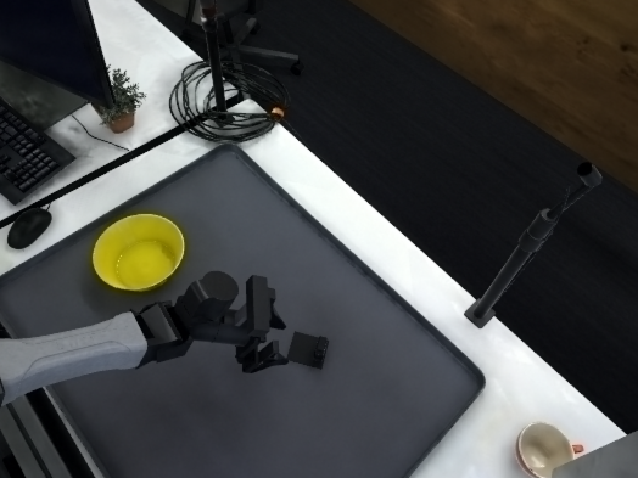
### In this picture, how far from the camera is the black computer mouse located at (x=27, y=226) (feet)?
Roughly 3.6 feet from the viewpoint.

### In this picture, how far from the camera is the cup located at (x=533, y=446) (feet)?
Roughly 3.1 feet from the viewpoint.

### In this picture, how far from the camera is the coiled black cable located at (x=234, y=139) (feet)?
Roughly 4.2 feet from the viewpoint.

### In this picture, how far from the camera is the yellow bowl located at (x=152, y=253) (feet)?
Roughly 3.6 feet from the viewpoint.

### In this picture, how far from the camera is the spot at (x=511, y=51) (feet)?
Roughly 7.6 feet from the viewpoint.

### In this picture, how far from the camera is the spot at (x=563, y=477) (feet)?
Roughly 2.6 feet from the viewpoint.

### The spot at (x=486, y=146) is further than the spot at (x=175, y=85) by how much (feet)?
It's 3.4 feet farther away.

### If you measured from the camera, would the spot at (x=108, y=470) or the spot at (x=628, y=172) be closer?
Going with the spot at (x=108, y=470).

